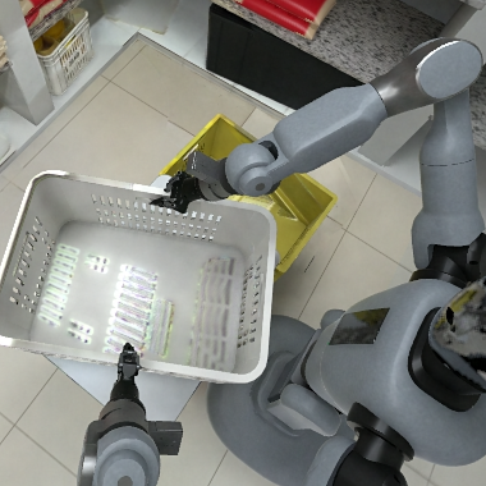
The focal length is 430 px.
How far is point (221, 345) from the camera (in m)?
1.12
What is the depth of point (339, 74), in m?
2.08
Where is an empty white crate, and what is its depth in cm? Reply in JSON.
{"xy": [197, 334], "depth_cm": 113.1}
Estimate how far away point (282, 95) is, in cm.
239.0
